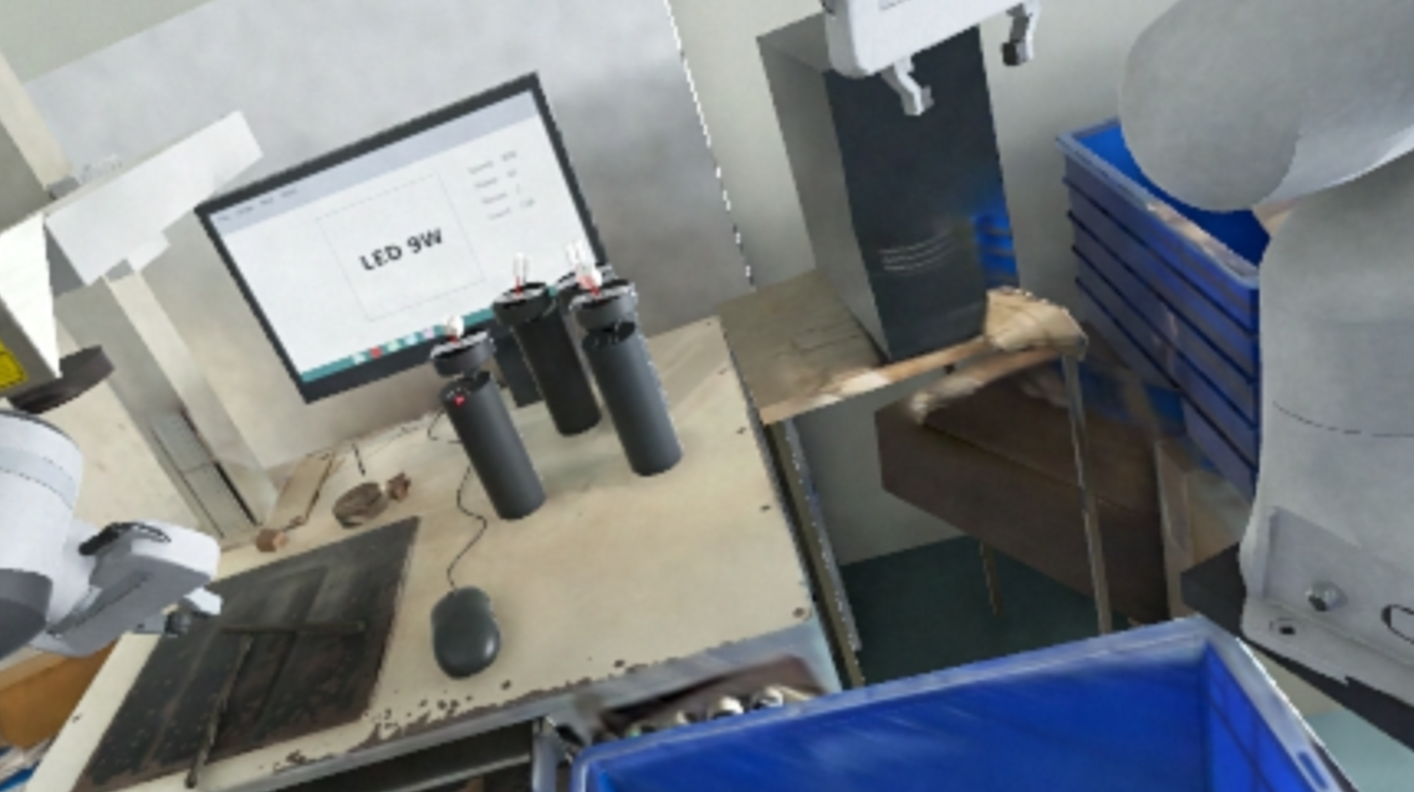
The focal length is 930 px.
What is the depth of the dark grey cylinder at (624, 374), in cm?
99.7
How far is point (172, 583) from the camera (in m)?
0.763
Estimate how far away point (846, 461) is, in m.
1.879
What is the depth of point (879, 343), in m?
1.153
